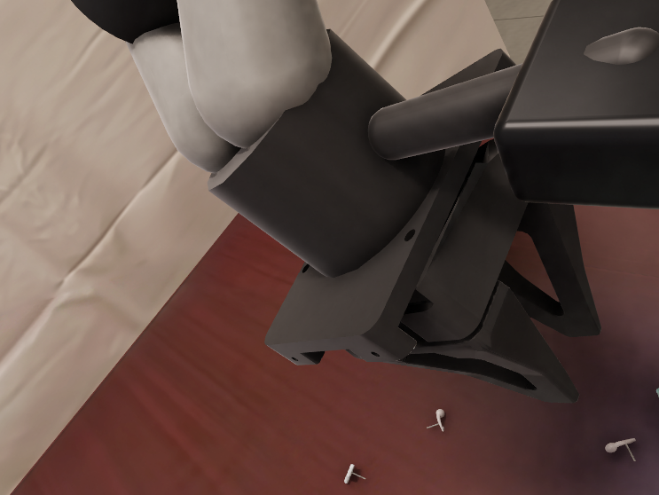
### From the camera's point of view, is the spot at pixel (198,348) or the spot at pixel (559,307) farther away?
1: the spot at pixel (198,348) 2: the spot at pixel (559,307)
1

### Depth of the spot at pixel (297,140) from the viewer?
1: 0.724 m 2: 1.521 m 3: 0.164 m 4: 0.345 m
3

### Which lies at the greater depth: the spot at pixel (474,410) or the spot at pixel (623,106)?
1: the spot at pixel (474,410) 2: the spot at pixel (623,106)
1

